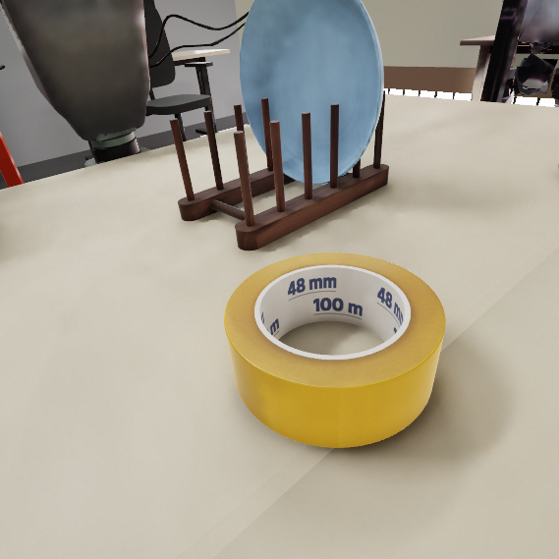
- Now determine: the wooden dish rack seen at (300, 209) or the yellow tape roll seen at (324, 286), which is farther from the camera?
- The wooden dish rack is further.
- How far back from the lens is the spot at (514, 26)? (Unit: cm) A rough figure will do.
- It's 142 cm away.
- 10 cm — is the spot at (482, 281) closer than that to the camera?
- No.
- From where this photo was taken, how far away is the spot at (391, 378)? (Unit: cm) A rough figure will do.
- About 16 cm from the camera.
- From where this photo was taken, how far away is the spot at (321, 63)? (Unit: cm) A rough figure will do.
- 39 cm, roughly.
